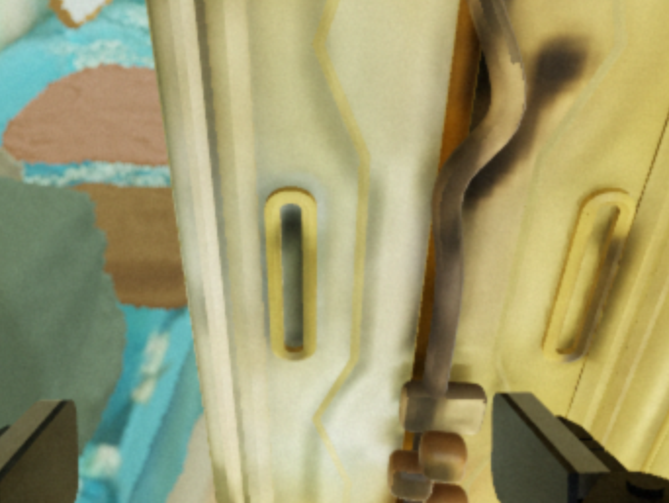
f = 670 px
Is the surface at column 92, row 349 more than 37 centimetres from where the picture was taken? No
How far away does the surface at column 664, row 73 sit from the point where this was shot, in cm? Approximately 20.9 centimetres
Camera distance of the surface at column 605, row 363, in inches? Approximately 11.3 inches
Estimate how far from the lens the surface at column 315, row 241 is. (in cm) Approximately 24.1 centimetres
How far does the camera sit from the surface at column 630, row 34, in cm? Approximately 20.1 centimetres
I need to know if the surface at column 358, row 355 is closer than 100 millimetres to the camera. No
